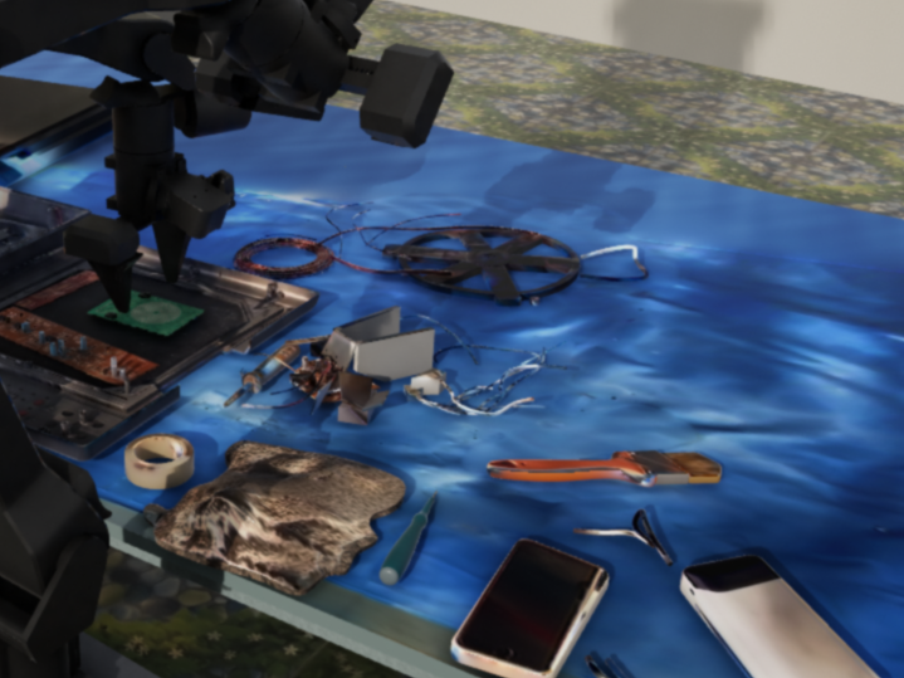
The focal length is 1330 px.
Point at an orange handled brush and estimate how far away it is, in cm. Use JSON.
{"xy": [644, 467], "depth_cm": 106.5}
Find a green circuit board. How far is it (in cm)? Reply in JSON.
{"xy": [162, 317], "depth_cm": 130.5}
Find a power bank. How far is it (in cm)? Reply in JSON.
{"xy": [775, 635], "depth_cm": 86.7}
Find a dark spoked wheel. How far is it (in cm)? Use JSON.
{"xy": [502, 261], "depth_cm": 144.9}
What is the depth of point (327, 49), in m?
0.861
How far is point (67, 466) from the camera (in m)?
0.782
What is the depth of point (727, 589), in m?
0.910
